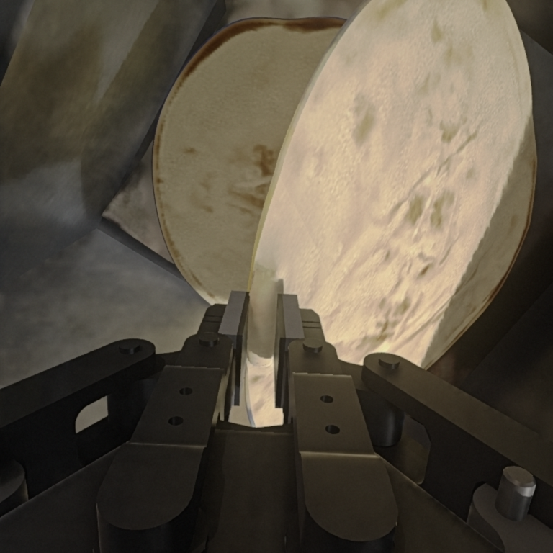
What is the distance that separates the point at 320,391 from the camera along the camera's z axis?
3.51 inches

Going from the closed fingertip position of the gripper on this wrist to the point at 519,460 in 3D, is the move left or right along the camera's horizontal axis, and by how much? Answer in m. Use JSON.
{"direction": "right", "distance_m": 0.047}

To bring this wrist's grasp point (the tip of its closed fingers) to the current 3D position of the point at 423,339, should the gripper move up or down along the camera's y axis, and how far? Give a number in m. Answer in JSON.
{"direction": "down", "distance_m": 0.024}

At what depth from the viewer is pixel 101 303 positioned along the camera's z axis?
0.936 ft

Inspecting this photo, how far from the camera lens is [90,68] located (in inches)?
7.60

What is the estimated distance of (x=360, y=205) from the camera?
198 millimetres

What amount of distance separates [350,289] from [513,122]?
158 millimetres

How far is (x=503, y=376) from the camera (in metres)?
0.357

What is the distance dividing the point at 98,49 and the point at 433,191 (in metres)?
0.170

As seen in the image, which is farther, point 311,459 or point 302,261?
point 302,261

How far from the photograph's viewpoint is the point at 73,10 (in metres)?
0.156

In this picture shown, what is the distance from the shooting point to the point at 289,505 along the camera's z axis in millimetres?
70

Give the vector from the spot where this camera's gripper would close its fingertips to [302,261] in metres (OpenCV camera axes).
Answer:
(0.015, -0.022, 0.019)

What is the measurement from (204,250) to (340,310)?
0.527 ft

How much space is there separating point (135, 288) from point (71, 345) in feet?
0.286

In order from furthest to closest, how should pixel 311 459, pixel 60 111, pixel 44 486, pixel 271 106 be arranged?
pixel 271 106, pixel 60 111, pixel 44 486, pixel 311 459

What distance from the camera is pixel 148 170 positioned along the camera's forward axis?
345 millimetres

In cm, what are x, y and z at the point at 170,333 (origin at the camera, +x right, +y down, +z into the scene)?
(-6.9, 3.7, 30.2)

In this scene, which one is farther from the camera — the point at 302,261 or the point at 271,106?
the point at 271,106

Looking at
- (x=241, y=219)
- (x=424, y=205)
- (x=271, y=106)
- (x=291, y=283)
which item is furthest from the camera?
(x=241, y=219)

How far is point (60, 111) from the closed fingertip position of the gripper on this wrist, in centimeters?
12.5

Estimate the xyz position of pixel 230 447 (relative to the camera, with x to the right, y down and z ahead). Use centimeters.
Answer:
(-0.8, 3.0, 8.1)

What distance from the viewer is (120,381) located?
102mm

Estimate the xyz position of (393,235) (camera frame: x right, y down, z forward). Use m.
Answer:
(0.057, -0.020, 0.224)

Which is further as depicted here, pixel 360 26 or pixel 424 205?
pixel 424 205

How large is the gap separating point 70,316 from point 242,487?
0.216m

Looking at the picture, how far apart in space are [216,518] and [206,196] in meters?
0.287
